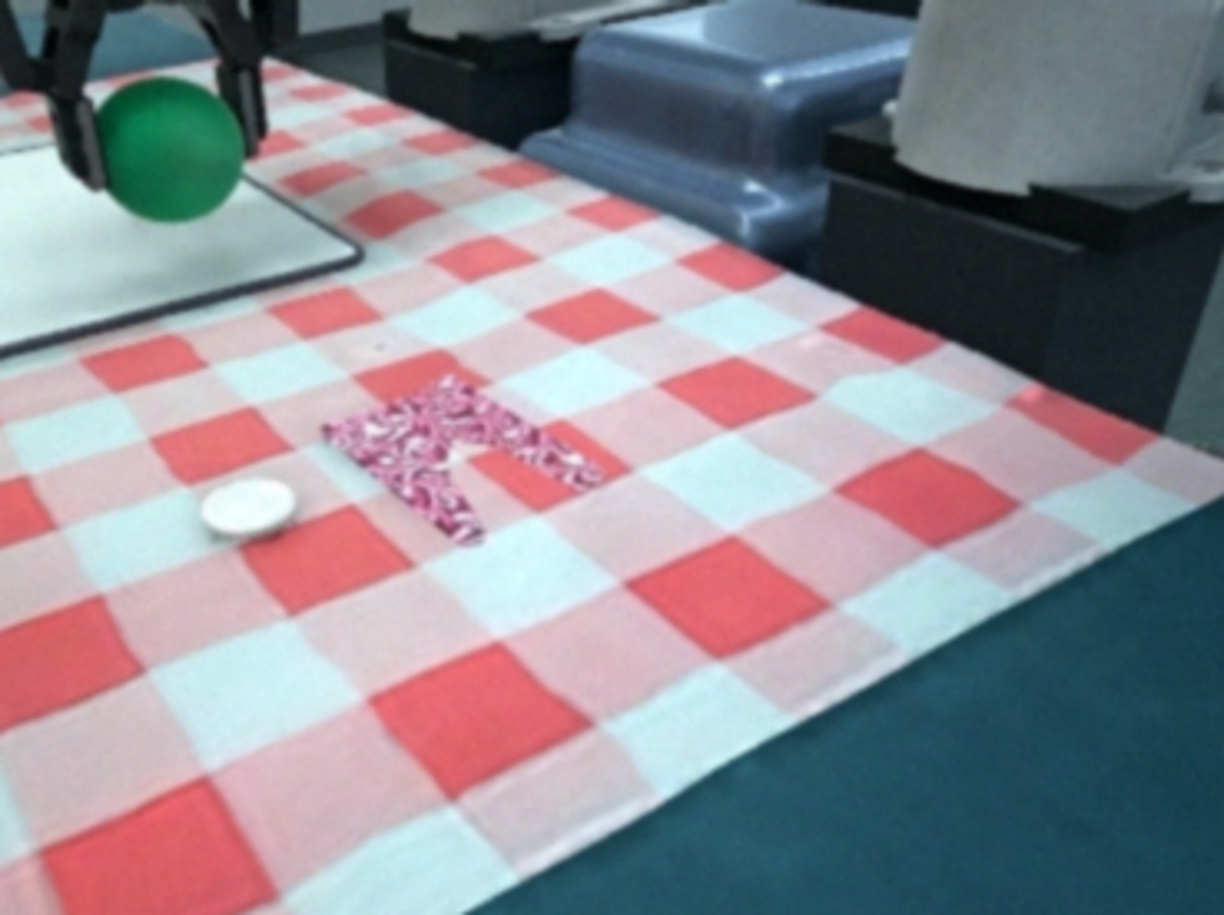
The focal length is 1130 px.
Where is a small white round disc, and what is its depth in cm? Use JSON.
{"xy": [250, 498], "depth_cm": 34.4}
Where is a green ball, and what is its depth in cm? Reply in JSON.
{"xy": [190, 170], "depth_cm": 45.9}
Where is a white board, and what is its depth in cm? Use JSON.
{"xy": [1, 266], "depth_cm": 53.6}
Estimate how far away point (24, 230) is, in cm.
57.9
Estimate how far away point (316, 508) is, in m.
0.35
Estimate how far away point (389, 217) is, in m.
0.57
